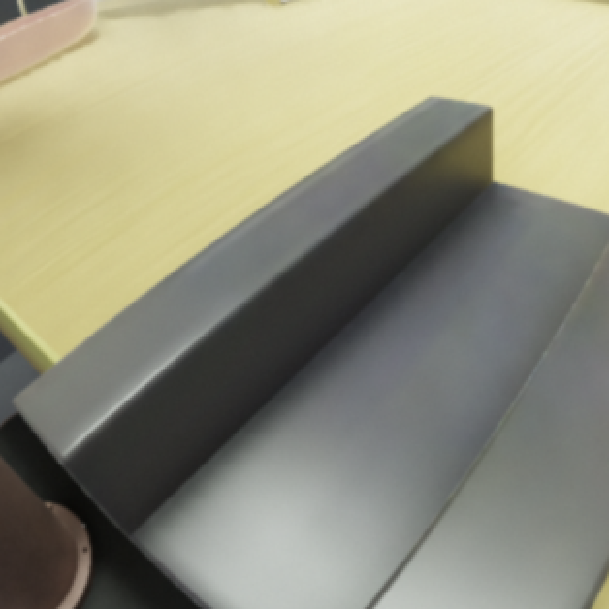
1. Estimate the depth separation of point <76, 545> relative to point <295, 309>. Tell me briefly.
51.2cm, approximately.
2. Less than 9cm between the lens and point <284, 243>? (Y/N)
Y
3. Tell me if point <443, 177> is farther away than point <111, 361>. (Y/N)
Y
4. Range to point <303, 400>? Tell me briefly.
Looks like 6.8cm.
5. Looking at this photo, what's the depth of point <412, 237>? Tell me briefly.
Roughly 8.3cm from the viewpoint.
6. Please estimate how far point <303, 400> lies from point <443, 177>. Tell me briefly.
Around 4.2cm, point to point.
